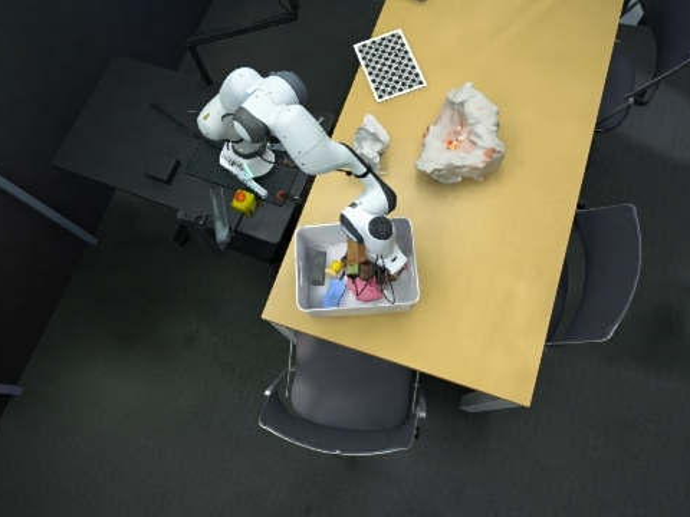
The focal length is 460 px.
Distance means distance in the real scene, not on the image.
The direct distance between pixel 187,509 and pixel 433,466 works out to 129 centimetres.
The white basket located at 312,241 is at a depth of 166 centimetres.
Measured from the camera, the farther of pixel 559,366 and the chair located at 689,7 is pixel 559,366.
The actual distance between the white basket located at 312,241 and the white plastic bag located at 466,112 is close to 69 centimetres.
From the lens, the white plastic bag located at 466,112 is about 165 centimetres away.
